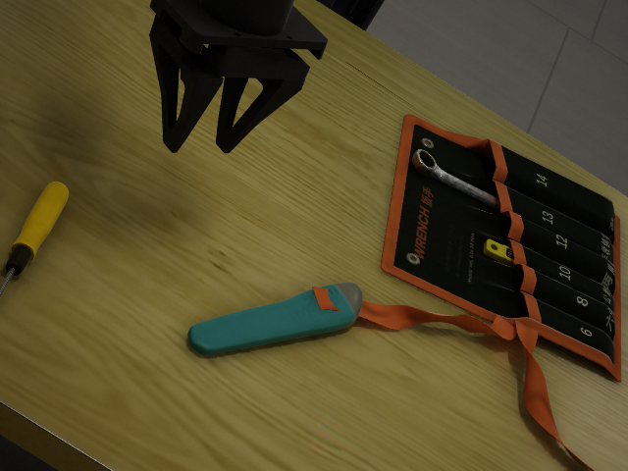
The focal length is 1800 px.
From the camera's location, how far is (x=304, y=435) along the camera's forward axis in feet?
3.843

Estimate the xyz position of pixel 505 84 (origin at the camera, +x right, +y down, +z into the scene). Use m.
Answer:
(0.329, -0.258, 3.089)

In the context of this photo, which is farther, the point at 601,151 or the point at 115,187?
the point at 601,151

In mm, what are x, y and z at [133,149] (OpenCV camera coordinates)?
(-129, -62, 1294)

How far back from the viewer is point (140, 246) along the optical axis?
1225 millimetres

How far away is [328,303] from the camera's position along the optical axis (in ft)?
4.103

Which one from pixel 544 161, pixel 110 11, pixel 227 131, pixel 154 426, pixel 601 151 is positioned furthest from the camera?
pixel 601 151

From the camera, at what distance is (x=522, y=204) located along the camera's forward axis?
57.00 inches

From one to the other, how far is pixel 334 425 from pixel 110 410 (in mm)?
162

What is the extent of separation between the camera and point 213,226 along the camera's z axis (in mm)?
1276

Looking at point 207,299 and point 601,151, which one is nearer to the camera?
point 207,299

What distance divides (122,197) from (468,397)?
28.2cm

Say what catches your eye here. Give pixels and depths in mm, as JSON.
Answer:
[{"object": "yellow screwdriver", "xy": [38, 219], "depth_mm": 1172}, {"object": "silver combination wrench", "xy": [460, 184], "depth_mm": 1441}]

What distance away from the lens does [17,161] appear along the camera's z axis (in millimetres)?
1228

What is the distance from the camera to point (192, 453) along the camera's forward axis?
1.115m

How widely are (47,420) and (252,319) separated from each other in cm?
18.4

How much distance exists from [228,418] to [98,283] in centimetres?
12.6

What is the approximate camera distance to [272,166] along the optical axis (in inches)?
53.38
